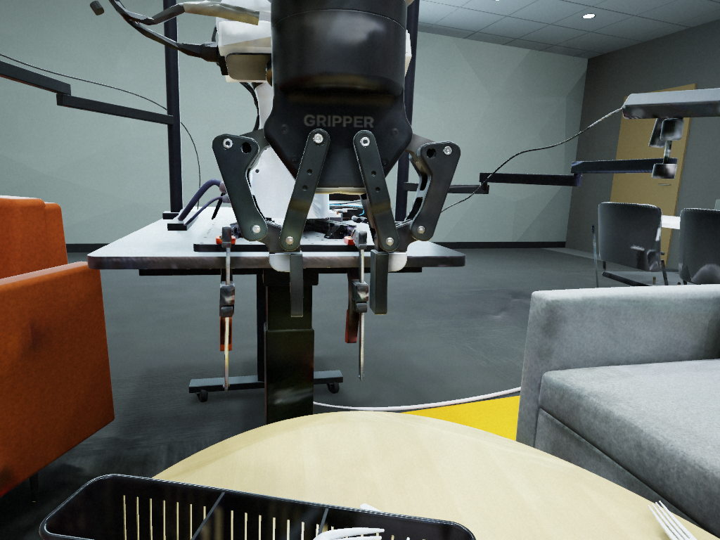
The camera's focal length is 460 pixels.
At what distance from the camera does the plastic utensil at pixel <672, 536> appear?

about 430 mm

At what distance from the camera does the point at <346, 41> appear?

about 224 mm

At what distance from the camera does the point at <557, 348> appear?

about 1162 mm

At what distance from the camera does the point at <688, 455> appear?

about 803 mm

At what distance from the camera does the point at <154, 228> appear?

about 1031 mm

